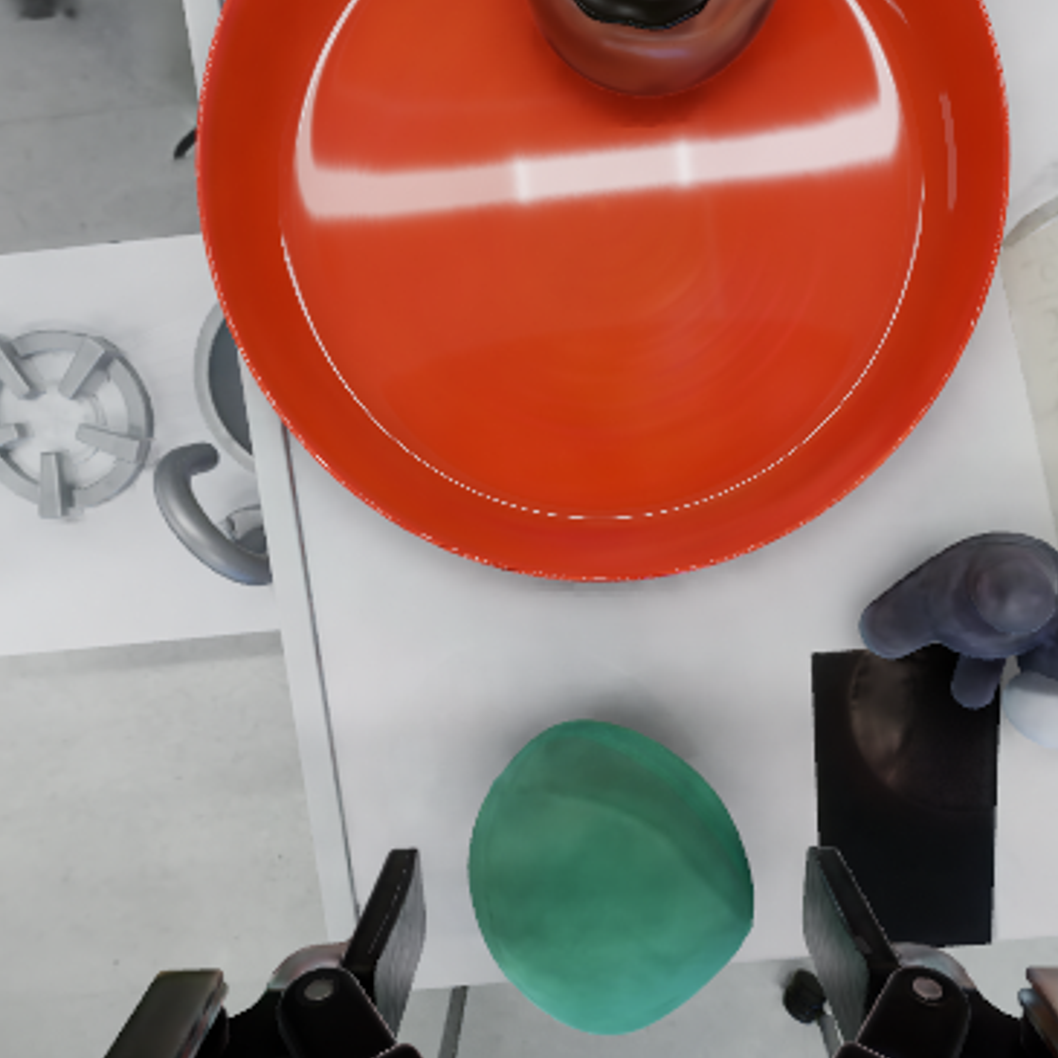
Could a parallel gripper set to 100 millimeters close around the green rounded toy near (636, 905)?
yes
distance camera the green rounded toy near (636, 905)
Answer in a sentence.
The depth at the green rounded toy near (636, 905) is 157 millimeters.
